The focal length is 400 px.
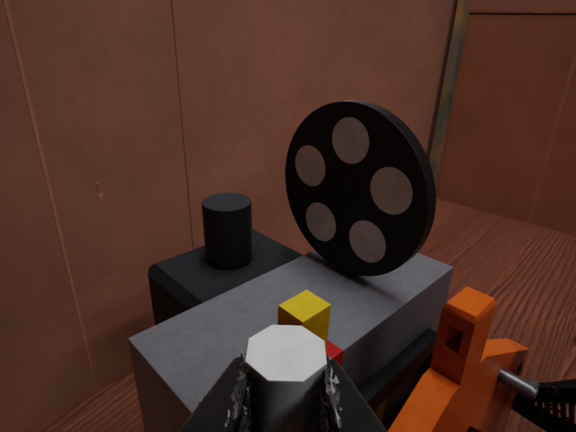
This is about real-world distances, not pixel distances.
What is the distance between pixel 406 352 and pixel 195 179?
1.018 feet

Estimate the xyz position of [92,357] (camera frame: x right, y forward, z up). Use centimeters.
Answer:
(-21.0, 43.4, -15.2)

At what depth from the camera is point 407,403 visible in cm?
17.0

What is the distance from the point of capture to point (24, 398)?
15.43 inches

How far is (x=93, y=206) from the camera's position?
0.39 meters

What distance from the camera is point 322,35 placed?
22.20 inches

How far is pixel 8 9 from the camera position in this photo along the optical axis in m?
0.30

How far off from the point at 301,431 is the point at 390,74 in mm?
740

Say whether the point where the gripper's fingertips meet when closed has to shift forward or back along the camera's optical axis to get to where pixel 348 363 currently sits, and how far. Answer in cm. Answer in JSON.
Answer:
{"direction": "forward", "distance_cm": 11.7}

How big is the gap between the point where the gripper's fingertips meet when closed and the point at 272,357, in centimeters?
1.2

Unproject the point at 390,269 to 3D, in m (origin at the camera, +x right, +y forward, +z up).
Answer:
(0.058, 0.228, -0.030)

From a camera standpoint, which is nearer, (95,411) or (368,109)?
(368,109)

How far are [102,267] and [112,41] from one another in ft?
0.71

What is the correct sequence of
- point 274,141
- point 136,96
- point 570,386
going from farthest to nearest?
point 274,141 > point 136,96 > point 570,386

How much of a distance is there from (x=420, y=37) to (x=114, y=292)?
699mm

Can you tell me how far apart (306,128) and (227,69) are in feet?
0.83

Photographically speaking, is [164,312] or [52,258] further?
[52,258]

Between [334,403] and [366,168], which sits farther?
[366,168]

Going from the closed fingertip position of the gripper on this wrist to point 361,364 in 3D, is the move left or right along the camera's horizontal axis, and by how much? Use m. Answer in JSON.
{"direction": "right", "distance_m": 0.040}

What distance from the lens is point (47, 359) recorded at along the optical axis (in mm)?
398

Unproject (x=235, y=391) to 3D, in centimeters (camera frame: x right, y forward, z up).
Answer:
(-0.9, 6.8, -3.0)

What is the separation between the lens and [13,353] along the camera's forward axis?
372 millimetres

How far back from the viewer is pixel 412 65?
0.79 metres

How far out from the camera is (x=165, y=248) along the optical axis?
0.47 meters

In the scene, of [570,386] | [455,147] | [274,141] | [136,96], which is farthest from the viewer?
[455,147]

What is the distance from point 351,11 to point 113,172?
0.42m

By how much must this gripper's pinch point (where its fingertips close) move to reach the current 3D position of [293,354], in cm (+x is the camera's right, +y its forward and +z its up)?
(0.2, -0.8, 0.8)
